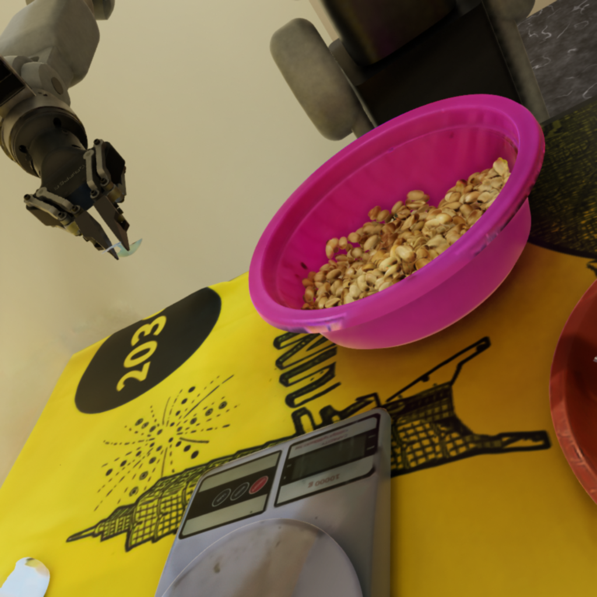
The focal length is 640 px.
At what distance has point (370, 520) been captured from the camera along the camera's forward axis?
34.5 cm

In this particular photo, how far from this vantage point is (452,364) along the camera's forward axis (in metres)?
0.43

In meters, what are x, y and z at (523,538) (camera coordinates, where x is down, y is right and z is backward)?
(0.117, 0.110, -0.314)

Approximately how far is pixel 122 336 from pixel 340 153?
369 mm

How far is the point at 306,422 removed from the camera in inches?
18.69

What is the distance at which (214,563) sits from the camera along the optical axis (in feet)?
1.24

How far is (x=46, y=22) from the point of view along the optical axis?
731 millimetres

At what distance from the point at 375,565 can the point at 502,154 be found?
325 mm

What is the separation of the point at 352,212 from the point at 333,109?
0.521 feet

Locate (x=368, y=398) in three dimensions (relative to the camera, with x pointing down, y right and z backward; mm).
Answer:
(71, 49, -456)

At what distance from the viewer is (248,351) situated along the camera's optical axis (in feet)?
1.98

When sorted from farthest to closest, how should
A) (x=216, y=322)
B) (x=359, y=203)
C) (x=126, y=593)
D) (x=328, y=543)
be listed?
(x=216, y=322), (x=359, y=203), (x=126, y=593), (x=328, y=543)

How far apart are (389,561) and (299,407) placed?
0.17 metres

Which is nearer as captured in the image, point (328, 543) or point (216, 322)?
point (328, 543)

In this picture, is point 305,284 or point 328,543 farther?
point 305,284

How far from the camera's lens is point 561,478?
1.069 ft

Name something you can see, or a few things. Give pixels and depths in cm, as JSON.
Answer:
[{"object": "magenta bowl", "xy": [449, 288], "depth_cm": 42.1}]

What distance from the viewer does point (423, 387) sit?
0.43m
